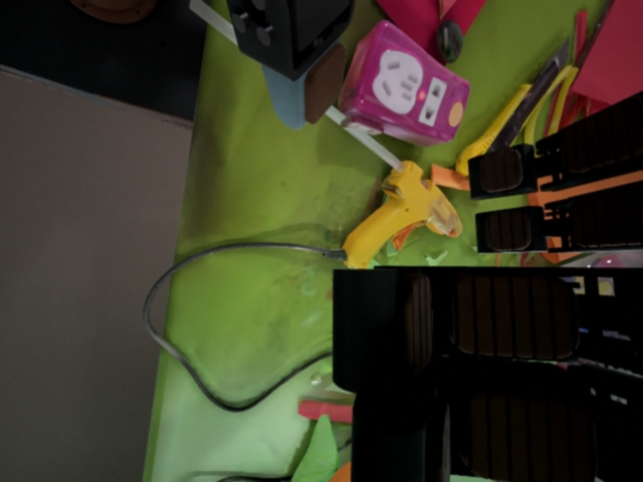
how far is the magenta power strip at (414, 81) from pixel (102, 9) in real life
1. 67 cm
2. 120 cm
1. 67 cm
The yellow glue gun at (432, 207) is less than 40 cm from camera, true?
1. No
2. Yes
2. Yes
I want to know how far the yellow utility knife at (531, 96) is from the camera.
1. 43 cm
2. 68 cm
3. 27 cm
3. 27 cm
